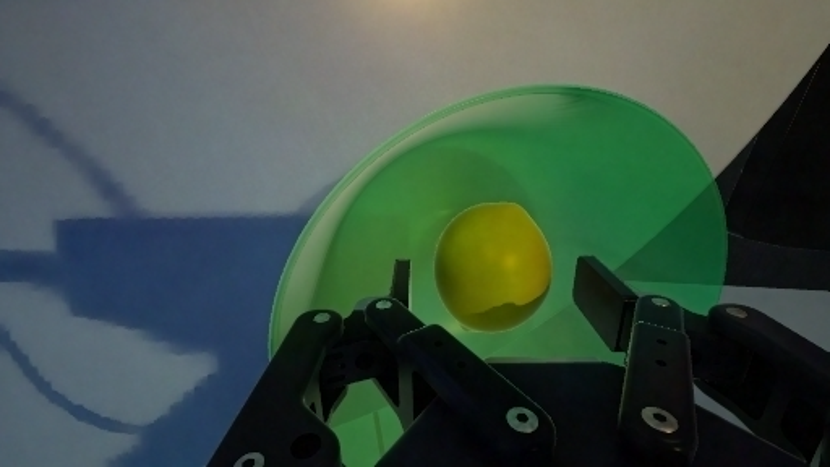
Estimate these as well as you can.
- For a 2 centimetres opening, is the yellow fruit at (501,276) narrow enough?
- Nope.
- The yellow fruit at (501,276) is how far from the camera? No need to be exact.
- ~15 centimetres.
